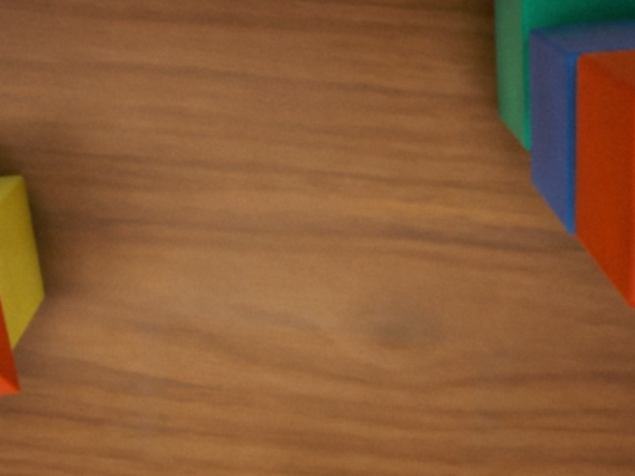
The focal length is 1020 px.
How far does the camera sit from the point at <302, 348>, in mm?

Looks like 233 mm.

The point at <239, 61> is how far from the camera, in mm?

Estimated at 211 mm.

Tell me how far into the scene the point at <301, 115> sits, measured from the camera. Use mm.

215 mm.

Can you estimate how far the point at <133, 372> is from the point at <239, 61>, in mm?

76 mm or so.

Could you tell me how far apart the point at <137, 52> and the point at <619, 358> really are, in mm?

Roughly 127 mm.

